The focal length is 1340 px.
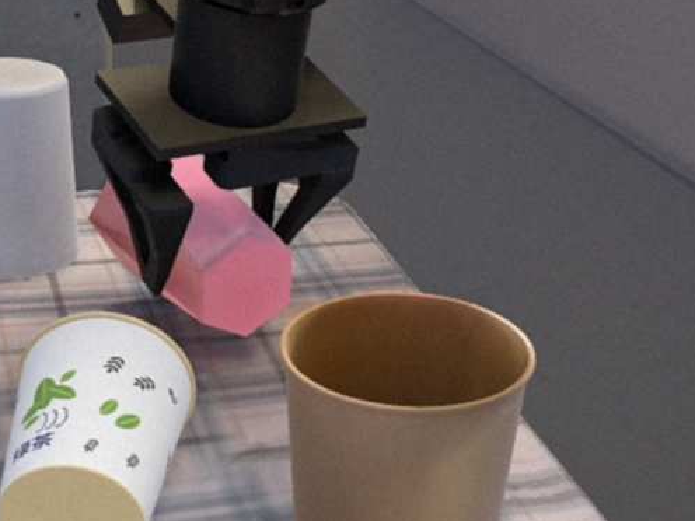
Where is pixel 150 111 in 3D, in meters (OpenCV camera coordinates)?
(-0.084, -0.063, 0.572)

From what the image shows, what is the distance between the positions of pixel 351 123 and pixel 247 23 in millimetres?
77

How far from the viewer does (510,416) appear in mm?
453

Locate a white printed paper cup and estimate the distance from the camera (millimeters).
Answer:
(70,462), 465 millimeters

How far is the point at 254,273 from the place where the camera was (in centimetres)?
62.1

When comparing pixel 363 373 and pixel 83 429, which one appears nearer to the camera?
pixel 83 429

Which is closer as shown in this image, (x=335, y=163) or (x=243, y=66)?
(x=243, y=66)

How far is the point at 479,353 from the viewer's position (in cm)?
50.1

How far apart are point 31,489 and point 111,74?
0.20 meters

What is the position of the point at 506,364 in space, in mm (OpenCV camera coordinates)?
(58, 38, 489)

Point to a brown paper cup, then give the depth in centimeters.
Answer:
[415,468], 44.0 centimeters

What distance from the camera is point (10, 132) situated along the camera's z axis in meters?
0.69

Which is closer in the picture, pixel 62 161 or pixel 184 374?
pixel 184 374

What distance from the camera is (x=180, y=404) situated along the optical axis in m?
0.53

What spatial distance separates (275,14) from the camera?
53.8 cm

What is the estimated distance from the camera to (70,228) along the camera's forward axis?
740mm

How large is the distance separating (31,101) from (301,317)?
0.895ft

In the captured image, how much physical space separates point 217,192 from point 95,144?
68 mm

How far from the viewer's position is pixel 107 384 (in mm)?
500
